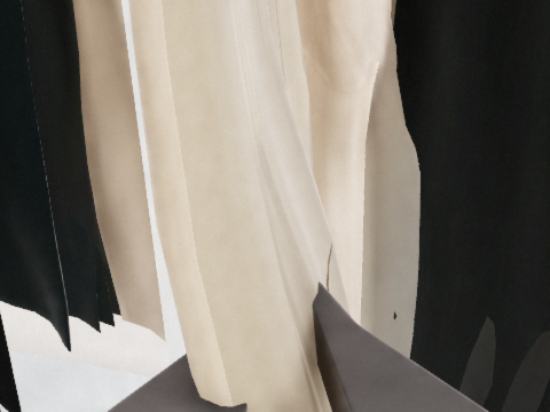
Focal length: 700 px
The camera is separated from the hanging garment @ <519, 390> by 29.1 inches.
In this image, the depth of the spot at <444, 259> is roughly 27.2 inches.
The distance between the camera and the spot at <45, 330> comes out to 59.8 inches.
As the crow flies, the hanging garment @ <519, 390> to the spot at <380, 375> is 27.5 inches.
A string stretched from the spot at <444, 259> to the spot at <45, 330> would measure 42.8 inches.
